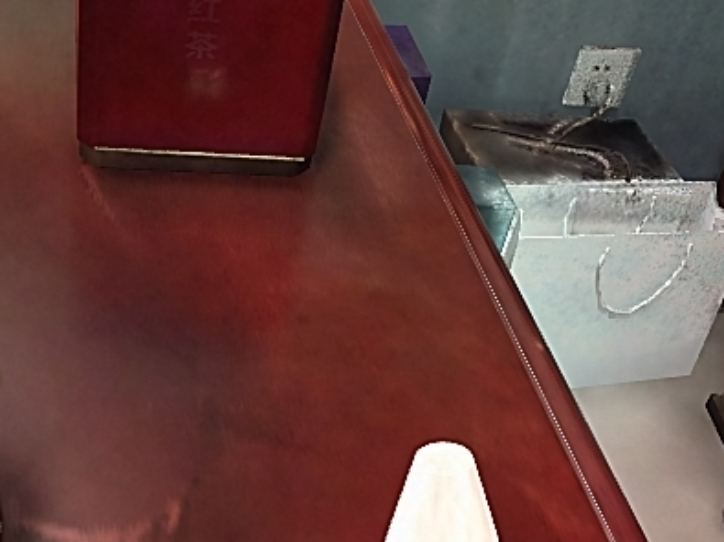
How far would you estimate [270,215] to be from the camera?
452mm

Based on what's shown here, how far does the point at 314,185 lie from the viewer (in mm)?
474

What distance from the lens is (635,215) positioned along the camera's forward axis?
1.418 metres

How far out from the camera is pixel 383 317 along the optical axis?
41.6cm

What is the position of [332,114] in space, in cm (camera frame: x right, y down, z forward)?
(-1.3, -7.1, 52.1)

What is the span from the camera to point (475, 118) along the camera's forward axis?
1.450 meters

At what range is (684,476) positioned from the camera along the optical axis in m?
1.368

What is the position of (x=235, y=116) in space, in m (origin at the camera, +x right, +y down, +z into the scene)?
(-0.049, -0.060, 0.449)

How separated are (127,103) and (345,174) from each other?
9.8cm

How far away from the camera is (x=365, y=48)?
0.576m

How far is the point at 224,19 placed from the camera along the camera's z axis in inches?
16.61

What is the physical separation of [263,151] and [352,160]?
0.159 ft
